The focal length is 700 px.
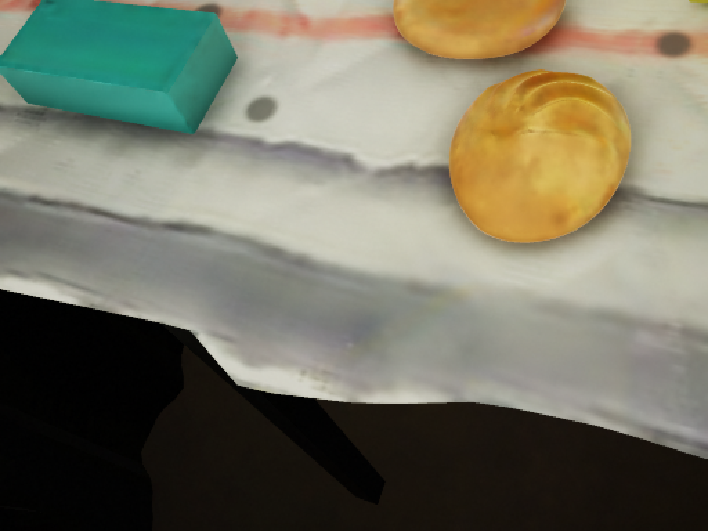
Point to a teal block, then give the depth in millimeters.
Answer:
(47,57), 190 millimeters

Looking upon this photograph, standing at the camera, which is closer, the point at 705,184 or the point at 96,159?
the point at 705,184

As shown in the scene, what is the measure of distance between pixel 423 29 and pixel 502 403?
0.096 m

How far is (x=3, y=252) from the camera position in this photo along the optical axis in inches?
7.10

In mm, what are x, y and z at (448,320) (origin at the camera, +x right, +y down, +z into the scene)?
(19, 11, 144)

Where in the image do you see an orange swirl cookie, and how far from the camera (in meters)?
[546, 172], 0.143 meters

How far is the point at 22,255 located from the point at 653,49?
0.163m

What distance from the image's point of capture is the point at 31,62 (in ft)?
0.624

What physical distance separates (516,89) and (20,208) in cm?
13.1

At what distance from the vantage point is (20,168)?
0.194 m

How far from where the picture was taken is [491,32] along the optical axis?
171 millimetres

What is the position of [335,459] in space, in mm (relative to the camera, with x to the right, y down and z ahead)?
(-18, 189, 683)

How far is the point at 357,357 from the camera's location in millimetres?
145

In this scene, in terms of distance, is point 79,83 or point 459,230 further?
point 79,83

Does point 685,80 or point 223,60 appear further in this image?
point 223,60

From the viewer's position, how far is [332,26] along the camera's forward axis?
193 mm

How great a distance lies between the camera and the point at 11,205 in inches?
7.38

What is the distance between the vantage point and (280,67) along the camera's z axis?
190mm

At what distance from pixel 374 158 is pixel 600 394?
2.94 inches
